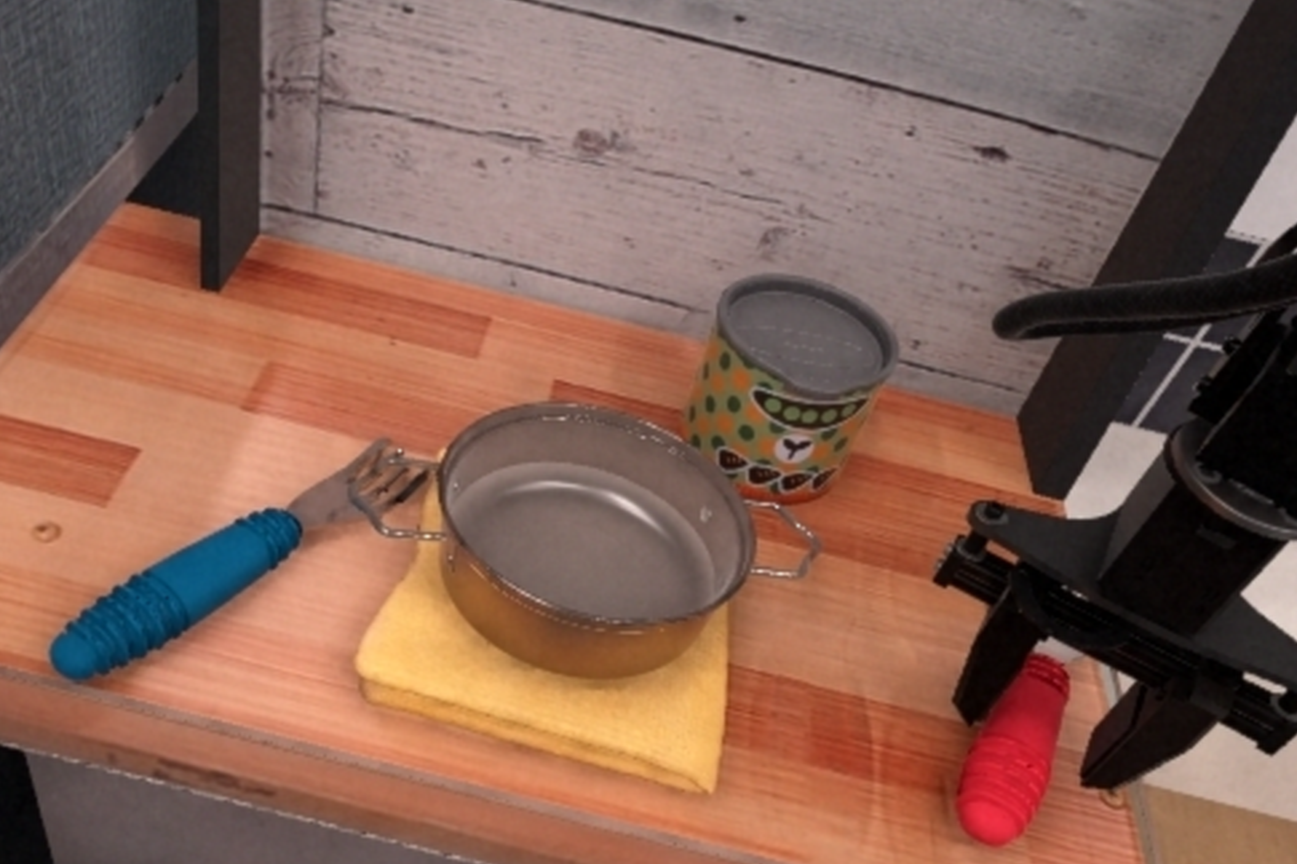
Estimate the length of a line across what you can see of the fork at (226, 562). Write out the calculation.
Physical size ≈ 2.0 cm
Opposite edges: (211, 535), (243, 590)
Size in the image = √((243 − 211)² + (590 − 535)²) = 64 px
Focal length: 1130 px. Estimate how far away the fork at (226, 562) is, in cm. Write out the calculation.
Depth = focal length × physical size ÷ size in the image = 1130 × 2.0 ÷ 64 = 35.3 cm
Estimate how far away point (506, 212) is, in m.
0.480
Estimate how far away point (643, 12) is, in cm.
41.4
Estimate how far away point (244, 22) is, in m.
0.425
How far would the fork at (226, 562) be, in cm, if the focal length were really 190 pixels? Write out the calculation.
Depth = focal length × physical size ÷ size in the image = 190 × 2.0 ÷ 64 = 5.9 cm
